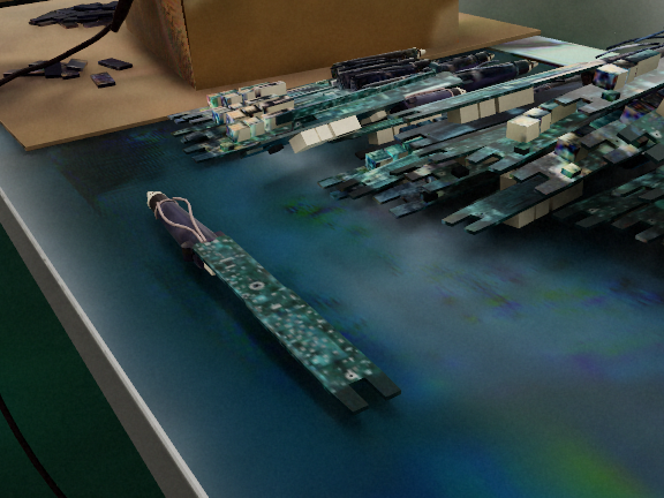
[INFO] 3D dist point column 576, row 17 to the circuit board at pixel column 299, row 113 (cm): 30
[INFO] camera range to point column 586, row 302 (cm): 24
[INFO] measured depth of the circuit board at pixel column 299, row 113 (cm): 37
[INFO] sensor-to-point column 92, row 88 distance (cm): 47
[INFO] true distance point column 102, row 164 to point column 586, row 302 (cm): 23
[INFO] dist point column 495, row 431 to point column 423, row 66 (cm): 28
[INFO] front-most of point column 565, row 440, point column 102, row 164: point column 565, row 440
